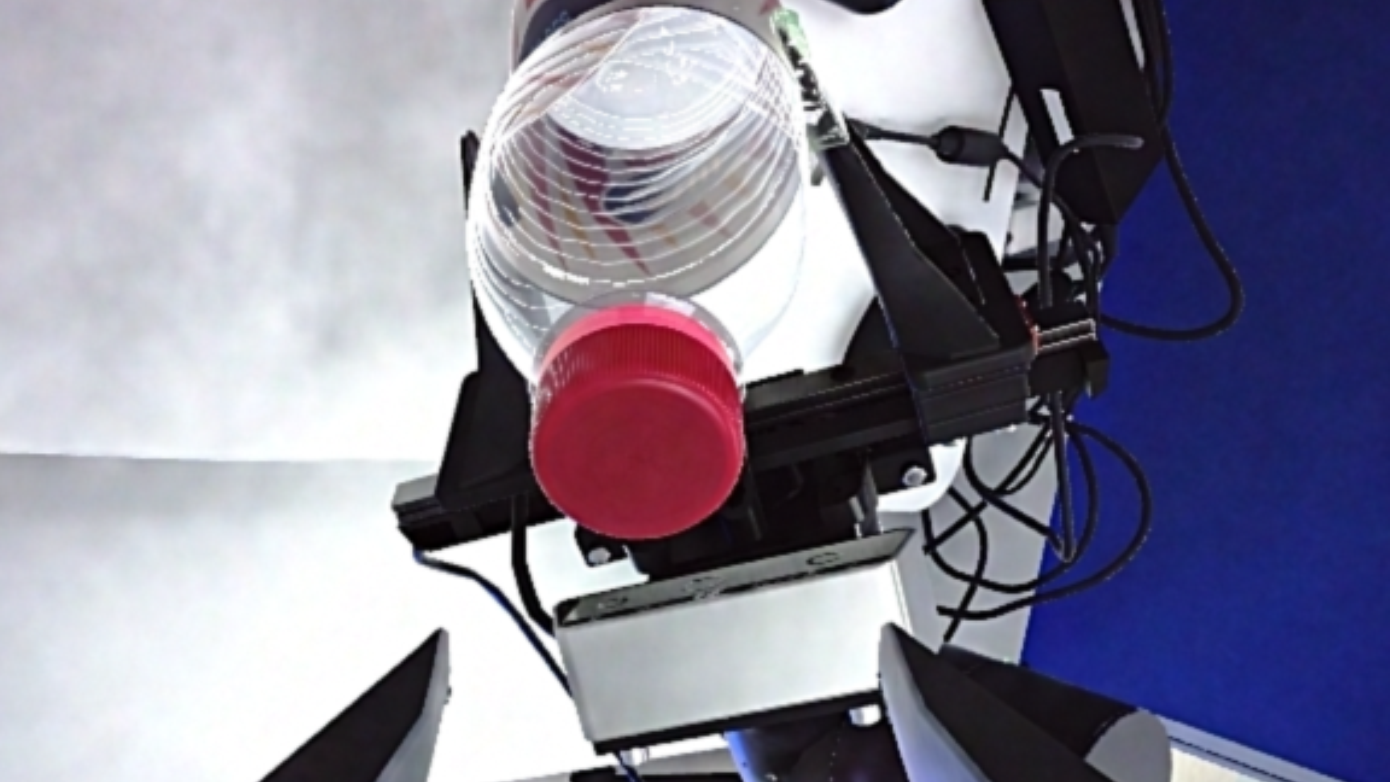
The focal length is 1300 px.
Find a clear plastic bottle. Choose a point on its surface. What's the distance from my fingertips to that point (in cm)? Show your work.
Where the fingertips would meet: pixel (671, 644), depth ≈ 15.1 cm
Clear plastic bottle: pixel (664, 39), depth ≈ 23.1 cm
Forward = object depth − fingertip depth = 23.1 − 15.1 = 8.0 cm
Right of the fingertips ≈ 0.2 cm
Down from the fingertips ≈ -9.7 cm
Straight-line distance = √(forward² + right² + down²) = √(8.0² + 0.2² + (-9.7)²) = 12.6 cm
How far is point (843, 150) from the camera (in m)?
0.264
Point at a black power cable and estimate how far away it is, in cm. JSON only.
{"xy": [954, 148], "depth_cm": 54.7}
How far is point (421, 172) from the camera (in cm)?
40.2
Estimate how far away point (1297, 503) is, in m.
0.689
